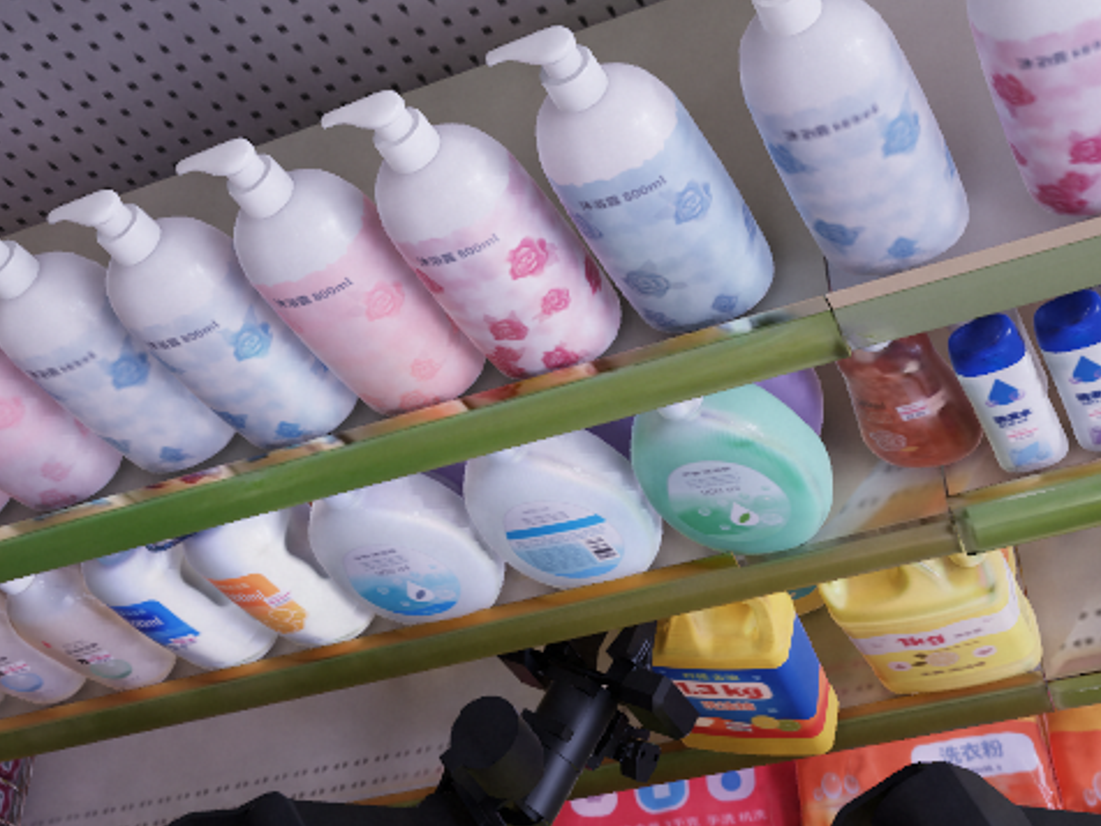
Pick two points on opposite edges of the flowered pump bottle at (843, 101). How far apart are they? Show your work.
Physical size ≈ 9.1 cm
Edges: (763, 138), (911, 71)
Size in the image = √((911 - 763)² + (138 - 71)²) = 162 px
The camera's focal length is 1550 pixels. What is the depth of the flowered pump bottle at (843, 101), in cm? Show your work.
Distance = focal length × physical size / size in the image = 1550 × 9.1 / 162 = 87.1 cm
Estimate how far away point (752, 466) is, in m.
1.117
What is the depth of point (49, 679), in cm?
139.9
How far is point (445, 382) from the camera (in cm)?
104.2
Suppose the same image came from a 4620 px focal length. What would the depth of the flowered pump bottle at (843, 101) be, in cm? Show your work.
Distance = focal length × physical size / size in the image = 4620 × 9.1 / 162 = 259.5 cm
